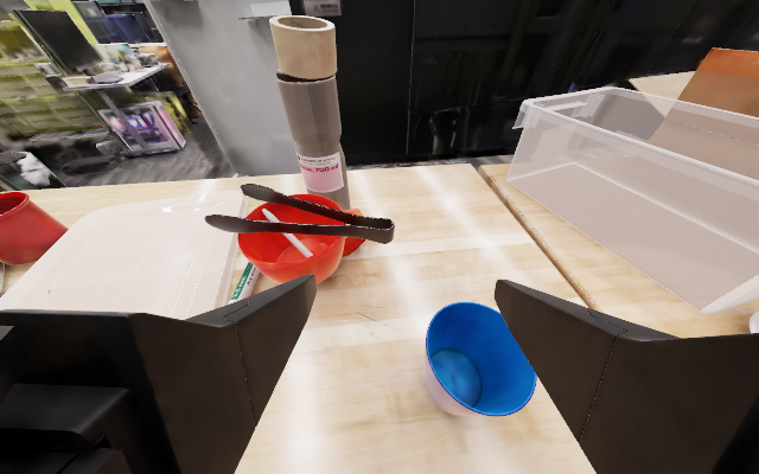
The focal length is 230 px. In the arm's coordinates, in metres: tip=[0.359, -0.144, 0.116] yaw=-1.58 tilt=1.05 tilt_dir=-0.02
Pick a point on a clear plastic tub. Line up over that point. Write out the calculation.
Clear plastic tub: at (691, 196)
Where the gripper would land: (390, 380)
Gap right in the picture ≈ 0.353 m
Gap up in the picture ≈ 0.173 m
Picture right, in the arm's axes = (cos(yaw), sin(yaw)) = (cos(-1.58), sin(-1.58)) = (-0.009, -1.000)
Picture up, in the arm's axes = (-sin(yaw), cos(yaw)) = (1.000, -0.009)
Move = gap right × picture right + gap up × picture up = 0.353 × (-0.009, -1.000) + 0.173 × (1.000, -0.009) = (0.170, -0.355) m
Goal = tip + move = (0.359, -0.144) + (0.170, -0.355) = (0.529, -0.499) m
Length of the move = √(0.170² + (-0.355)²) = 0.394 m
Lined up before the move (within 0.02 m)? 0.394 ≥ 0.02, so no
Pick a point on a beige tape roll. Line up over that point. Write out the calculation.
Beige tape roll: at (313, 36)
Where the gripper would land: (390, 380)
Gap right in the picture ≈ -0.083 m
Gap up in the picture ≈ 0.231 m
Picture right, in the arm's axes = (cos(yaw), sin(yaw)) = (cos(-1.58), sin(-1.58)) = (-0.009, -1.000)
Picture up, in the arm's axes = (-sin(yaw), cos(yaw)) = (1.000, -0.009)
Move = gap right × picture right + gap up × picture up = -0.083 × (-0.009, -1.000) + 0.231 × (1.000, -0.009) = (0.232, 0.081) m
Goal = tip + move = (0.359, -0.144) + (0.232, 0.081) = (0.591, -0.063) m
Length of the move = √(0.232² + 0.081²) = 0.246 m
Lined up before the move (within 0.02 m)? 0.246 ≥ 0.02, so no
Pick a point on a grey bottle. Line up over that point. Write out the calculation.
Grey bottle: at (312, 116)
Where the gripper would land: (390, 380)
Gap right in the picture ≈ -0.102 m
Gap up in the picture ≈ 0.237 m
Picture right, in the arm's axes = (cos(yaw), sin(yaw)) = (cos(-1.58), sin(-1.58)) = (-0.009, -1.000)
Picture up, in the arm's axes = (-sin(yaw), cos(yaw)) = (1.000, -0.009)
Move = gap right × picture right + gap up × picture up = -0.102 × (-0.009, -1.000) + 0.237 × (1.000, -0.009) = (0.238, 0.100) m
Goal = tip + move = (0.359, -0.144) + (0.238, 0.100) = (0.597, -0.044) m
Length of the move = √(0.238² + 0.100²) = 0.258 m
Lined up before the move (within 0.02 m)? 0.258 ≥ 0.02, so no
